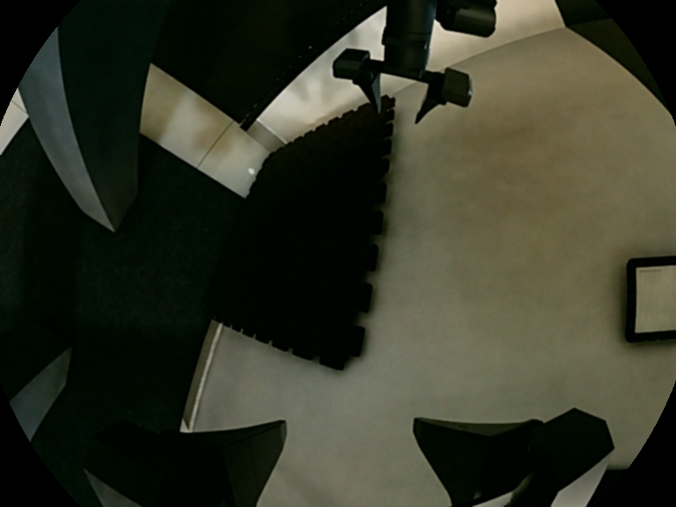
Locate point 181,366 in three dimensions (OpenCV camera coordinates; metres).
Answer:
(-0.491, 0.355, 0.619)

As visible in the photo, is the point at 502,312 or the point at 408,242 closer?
the point at 502,312

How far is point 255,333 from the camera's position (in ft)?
1.45

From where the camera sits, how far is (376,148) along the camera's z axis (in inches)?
17.61

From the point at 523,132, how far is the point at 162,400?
1065 mm

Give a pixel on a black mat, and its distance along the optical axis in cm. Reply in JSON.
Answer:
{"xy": [289, 253], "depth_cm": 47.9}

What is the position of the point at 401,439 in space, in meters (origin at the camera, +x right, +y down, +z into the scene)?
(0.064, 0.187, 0.196)

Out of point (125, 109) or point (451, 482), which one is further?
point (125, 109)

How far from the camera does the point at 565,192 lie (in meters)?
0.18

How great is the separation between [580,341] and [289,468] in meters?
0.38

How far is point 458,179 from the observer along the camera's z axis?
30.7 centimetres

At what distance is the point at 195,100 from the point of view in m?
0.73

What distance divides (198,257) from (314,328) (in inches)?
22.27

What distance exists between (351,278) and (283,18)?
2.290ft

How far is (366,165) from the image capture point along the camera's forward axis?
1.451 ft

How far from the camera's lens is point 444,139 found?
0.36 meters

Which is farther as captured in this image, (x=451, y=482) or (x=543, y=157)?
(x=543, y=157)

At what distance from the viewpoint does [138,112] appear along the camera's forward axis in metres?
0.27
